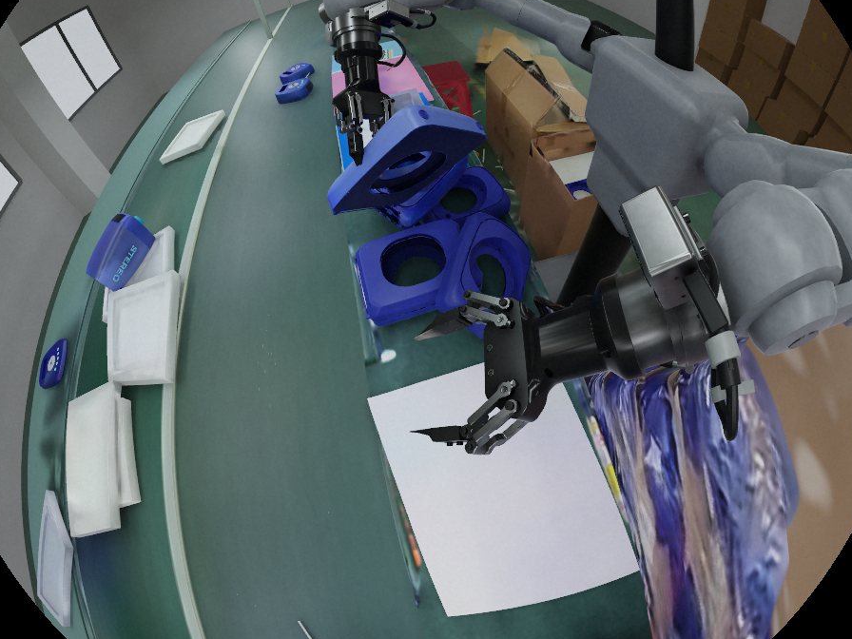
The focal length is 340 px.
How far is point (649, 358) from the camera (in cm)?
16.2
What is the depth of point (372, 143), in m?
0.42
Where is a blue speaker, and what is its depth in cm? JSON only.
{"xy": [131, 248], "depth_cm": 82.0}
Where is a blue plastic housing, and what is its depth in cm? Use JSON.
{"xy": [407, 304], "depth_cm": 61.7}
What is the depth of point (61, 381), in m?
0.72
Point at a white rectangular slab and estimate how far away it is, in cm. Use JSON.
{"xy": [86, 479], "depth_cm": 49.4}
